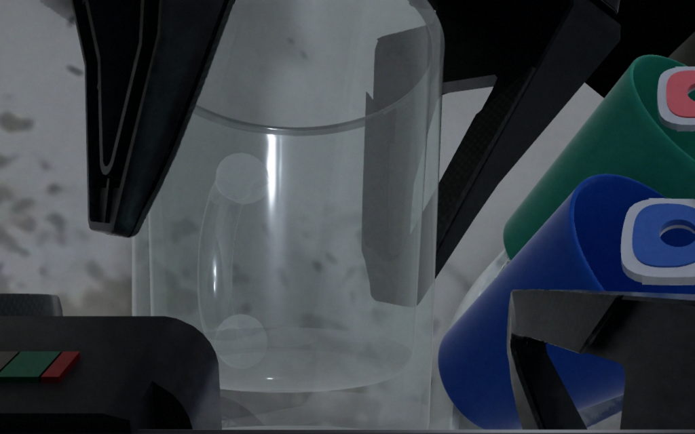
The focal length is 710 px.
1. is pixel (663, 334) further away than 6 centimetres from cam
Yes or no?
Yes
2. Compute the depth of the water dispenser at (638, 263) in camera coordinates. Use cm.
~22.7 centimetres
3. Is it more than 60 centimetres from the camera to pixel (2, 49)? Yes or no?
No
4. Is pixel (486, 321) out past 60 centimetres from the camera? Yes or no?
No
